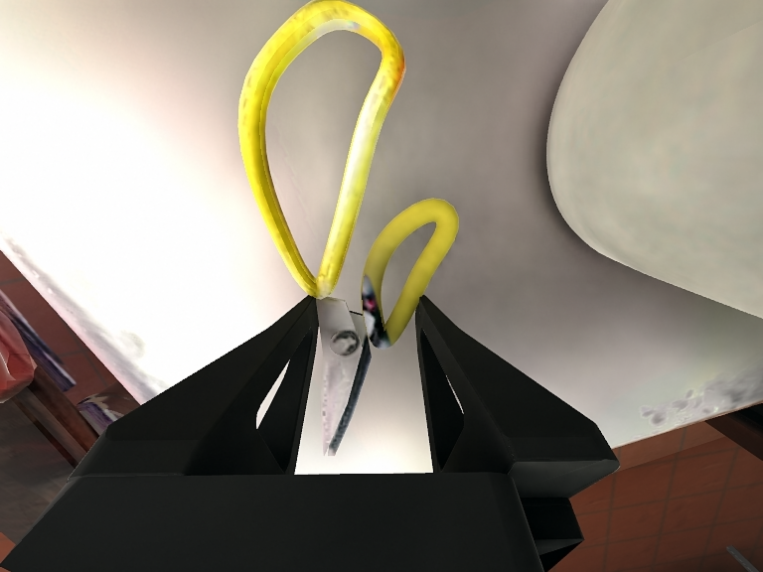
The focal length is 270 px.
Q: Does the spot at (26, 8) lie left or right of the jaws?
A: left
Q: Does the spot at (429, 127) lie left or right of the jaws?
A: right
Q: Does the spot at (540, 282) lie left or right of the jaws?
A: right
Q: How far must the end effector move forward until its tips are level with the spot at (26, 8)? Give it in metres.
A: 0.081 m
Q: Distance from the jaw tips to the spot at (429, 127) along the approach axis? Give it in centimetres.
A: 6.9 cm
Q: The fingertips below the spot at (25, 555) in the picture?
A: no
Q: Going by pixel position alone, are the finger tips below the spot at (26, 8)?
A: yes
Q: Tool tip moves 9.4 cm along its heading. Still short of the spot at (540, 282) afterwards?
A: no
